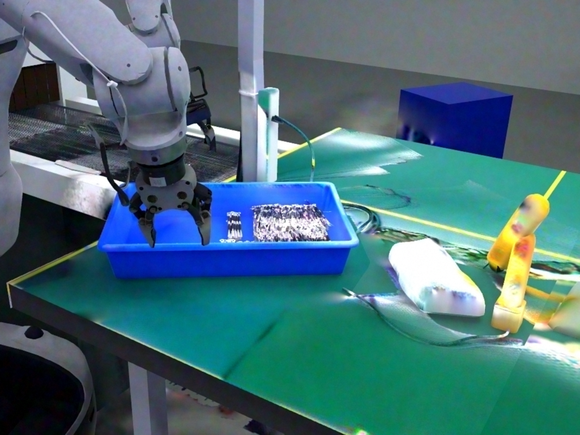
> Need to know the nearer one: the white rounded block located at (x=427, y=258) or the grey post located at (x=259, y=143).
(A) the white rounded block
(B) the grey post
(A)
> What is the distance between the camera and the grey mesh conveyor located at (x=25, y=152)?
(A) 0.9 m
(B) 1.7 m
(B)
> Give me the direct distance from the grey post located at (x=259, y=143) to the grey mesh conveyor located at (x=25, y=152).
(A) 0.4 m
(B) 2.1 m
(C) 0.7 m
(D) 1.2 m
(C)
